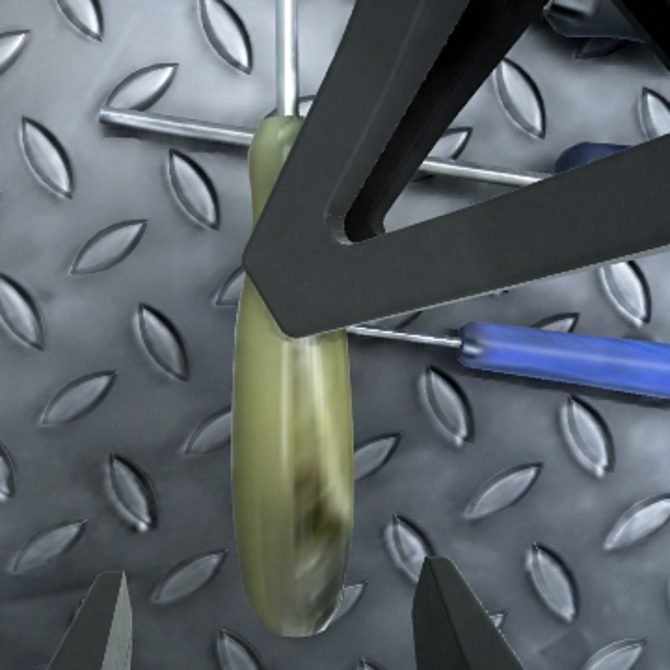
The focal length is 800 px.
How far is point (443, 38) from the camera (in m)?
0.098
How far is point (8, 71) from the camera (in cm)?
24.5
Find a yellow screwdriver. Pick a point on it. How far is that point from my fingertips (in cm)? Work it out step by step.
Where the fingertips would meet: at (272, 585), depth ≈ 11.0 cm
Yellow screwdriver: at (281, 574), depth ≈ 11.5 cm
Forward = object depth − fingertip depth = 11.5 − 11.0 = 0.5 cm
Right of the fingertips ≈ 0.2 cm
Down from the fingertips ≈ 0.0 cm
Straight-line distance = √(forward² + right² + down²) = √(0.5² + 0.2² + 0.0²) = 0.5 cm
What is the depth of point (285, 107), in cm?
12.0
